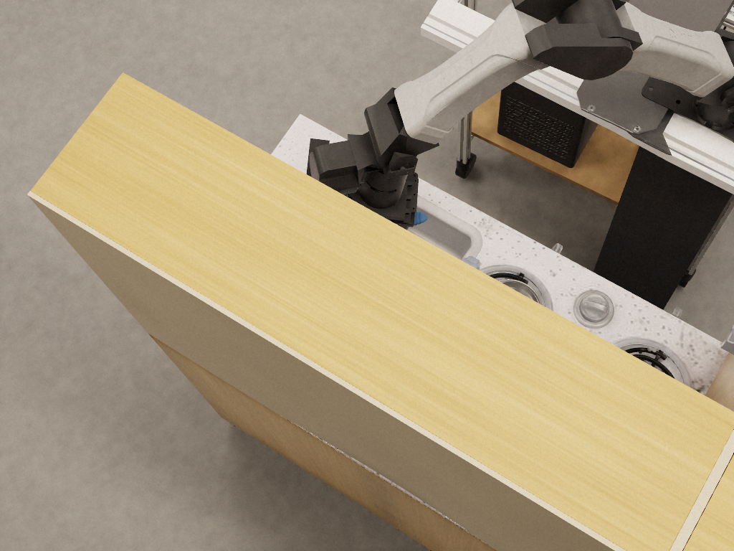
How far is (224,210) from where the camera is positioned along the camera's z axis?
105.0 cm

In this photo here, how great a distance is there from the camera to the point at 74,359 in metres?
2.136

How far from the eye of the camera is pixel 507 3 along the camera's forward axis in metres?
2.349

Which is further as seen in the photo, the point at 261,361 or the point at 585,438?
the point at 261,361

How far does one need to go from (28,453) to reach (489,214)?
1.013 m

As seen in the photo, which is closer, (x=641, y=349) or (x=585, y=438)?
(x=585, y=438)

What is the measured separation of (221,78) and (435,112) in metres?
1.223

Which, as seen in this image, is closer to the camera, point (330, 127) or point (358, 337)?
point (358, 337)

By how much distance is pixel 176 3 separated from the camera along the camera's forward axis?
240.7 cm

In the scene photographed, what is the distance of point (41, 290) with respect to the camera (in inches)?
86.27

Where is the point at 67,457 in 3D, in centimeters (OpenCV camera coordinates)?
(-57.2, 34.7, 206.8)

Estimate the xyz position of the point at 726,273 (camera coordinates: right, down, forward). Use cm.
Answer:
(69.8, -0.3, 210.6)

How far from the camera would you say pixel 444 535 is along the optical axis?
61.73 inches

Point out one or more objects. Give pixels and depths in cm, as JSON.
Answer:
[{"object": "stove knob", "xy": [598, 307], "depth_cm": 144.0}]

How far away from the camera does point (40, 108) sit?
233.8 cm

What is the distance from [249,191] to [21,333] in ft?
4.140

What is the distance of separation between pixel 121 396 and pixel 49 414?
0.144 meters

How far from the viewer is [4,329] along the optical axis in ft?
7.110
